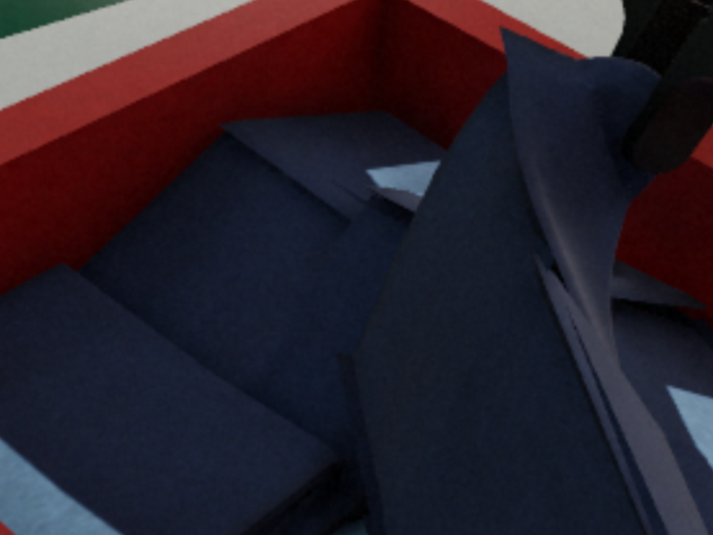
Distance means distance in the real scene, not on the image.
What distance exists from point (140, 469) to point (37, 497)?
2.7 centimetres

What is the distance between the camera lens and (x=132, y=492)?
0.318m

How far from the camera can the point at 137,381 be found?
349 millimetres

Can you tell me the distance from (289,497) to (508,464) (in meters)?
0.110

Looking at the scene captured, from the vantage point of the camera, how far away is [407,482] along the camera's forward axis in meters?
0.256

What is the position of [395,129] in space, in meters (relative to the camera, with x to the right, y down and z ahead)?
(0.016, -0.052, 0.452)

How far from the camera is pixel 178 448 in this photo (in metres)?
0.330

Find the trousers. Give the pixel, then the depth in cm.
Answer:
(240,394), 34.7 cm

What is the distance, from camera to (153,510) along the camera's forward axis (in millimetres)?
313

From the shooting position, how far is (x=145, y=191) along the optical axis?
40.1cm

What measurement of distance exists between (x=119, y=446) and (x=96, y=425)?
1.0 cm

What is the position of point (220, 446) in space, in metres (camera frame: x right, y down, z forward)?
(-0.037, 0.050, 0.330)

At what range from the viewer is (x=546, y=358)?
21.1cm

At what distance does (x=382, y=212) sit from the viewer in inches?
14.60
